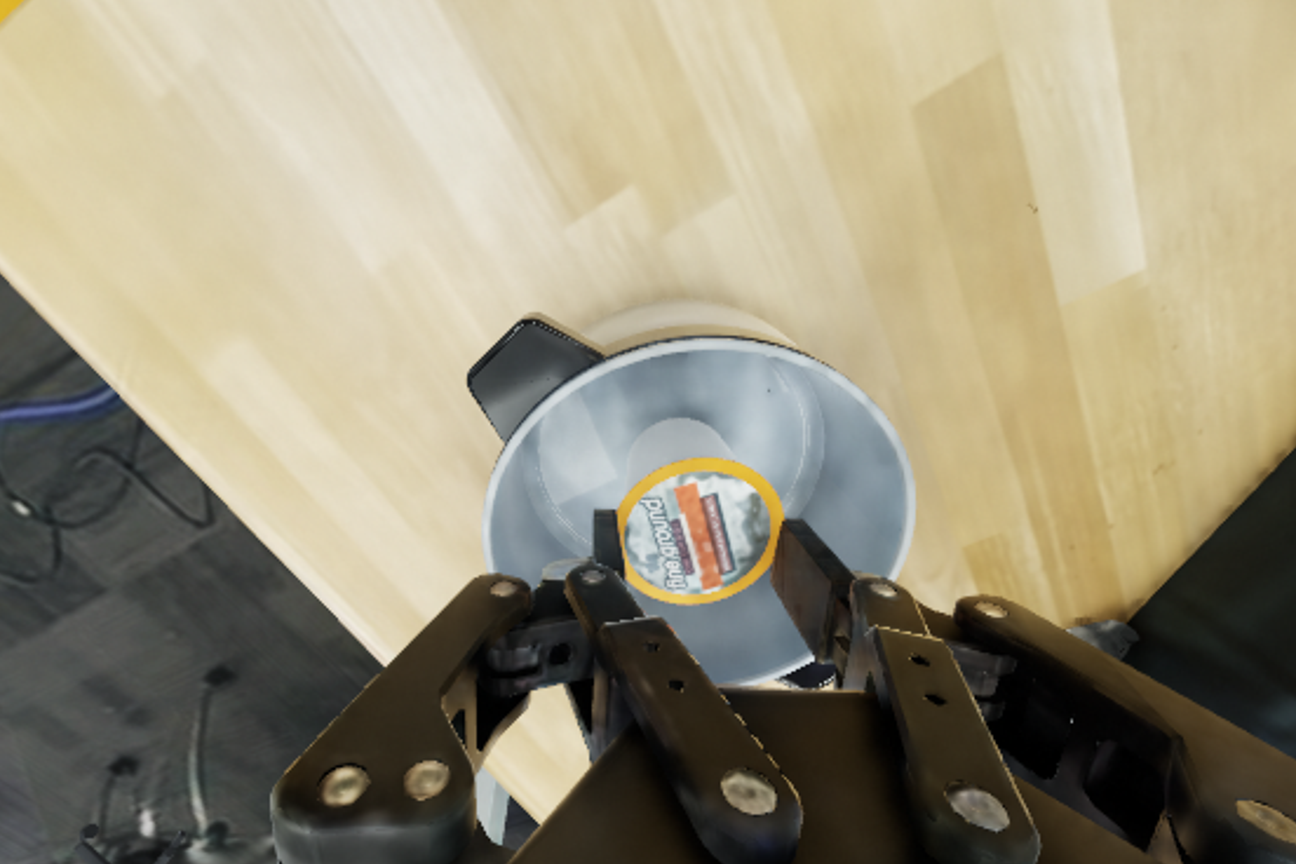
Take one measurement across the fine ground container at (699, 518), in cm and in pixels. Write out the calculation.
True span: about 5.4 cm
Opposite edges: (683, 603), (716, 434)
Span in the image = sqrt((716 - 683)^2 + (603 - 434)^2) = 172 px
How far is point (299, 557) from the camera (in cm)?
24.3
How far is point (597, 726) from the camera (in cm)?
9.8
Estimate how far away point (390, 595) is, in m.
0.25
